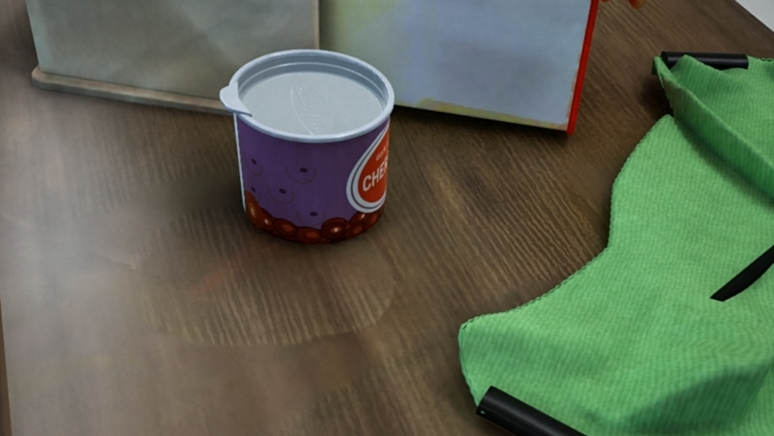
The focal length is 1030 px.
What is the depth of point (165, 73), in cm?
48.9
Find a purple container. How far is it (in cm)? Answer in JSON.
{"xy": [349, 172], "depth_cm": 39.9}
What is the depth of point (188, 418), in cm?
35.5
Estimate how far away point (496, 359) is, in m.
0.36
